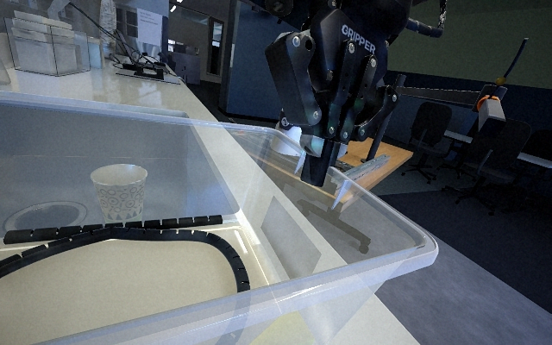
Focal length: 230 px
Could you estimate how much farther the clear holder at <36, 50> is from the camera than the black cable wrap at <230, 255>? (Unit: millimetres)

545

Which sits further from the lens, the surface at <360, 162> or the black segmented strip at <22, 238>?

surface at <360, 162>

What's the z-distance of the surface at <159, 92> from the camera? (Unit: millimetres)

929

